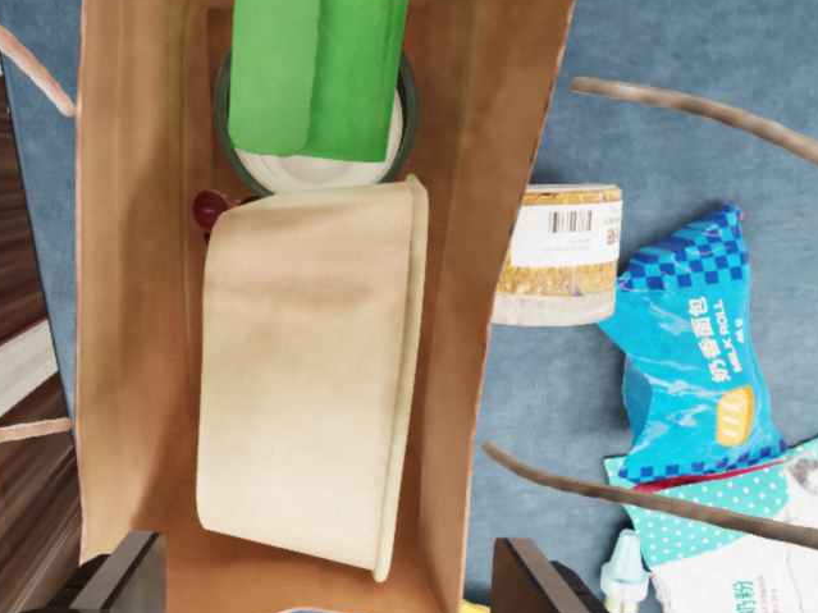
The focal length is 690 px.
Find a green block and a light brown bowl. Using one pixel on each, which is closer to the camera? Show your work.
Green block: at (324, 59), depth ≈ 25.7 cm
Light brown bowl: at (334, 438), depth ≈ 18.0 cm
Compare the depths: 18.0 < 25.7
Closer to the camera: light brown bowl
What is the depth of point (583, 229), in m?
0.340
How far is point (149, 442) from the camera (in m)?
0.241
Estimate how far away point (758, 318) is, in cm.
44.2
